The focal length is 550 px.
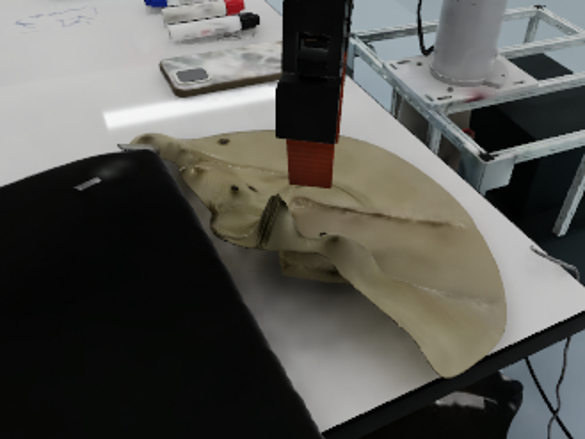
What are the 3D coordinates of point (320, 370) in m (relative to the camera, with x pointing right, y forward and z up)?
(0.019, 0.352, -0.100)

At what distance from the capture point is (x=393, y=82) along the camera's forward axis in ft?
3.733

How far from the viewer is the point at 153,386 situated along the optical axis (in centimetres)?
29.1

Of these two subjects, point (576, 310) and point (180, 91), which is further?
point (180, 91)

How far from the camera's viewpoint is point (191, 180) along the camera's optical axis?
1.449ft

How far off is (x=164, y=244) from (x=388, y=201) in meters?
0.202

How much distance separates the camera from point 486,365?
1.177 feet

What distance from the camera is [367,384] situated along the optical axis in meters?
0.343

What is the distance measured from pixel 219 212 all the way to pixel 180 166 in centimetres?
7.0

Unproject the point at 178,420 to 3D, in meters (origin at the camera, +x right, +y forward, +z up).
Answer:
(-0.057, 0.275, -0.102)

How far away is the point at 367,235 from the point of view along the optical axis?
44.0 centimetres

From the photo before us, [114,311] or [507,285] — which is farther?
[507,285]

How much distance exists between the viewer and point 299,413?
0.280 meters

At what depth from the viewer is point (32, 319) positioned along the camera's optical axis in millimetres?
325

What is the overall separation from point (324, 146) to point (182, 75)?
1.237ft

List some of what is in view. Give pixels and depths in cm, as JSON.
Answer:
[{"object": "beige hat", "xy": [429, 279], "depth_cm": 40.6}, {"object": "smartphone", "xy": [192, 77], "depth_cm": 63.5}]

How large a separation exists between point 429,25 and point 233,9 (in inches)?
27.73

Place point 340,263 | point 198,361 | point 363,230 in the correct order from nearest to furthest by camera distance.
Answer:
point 198,361, point 340,263, point 363,230
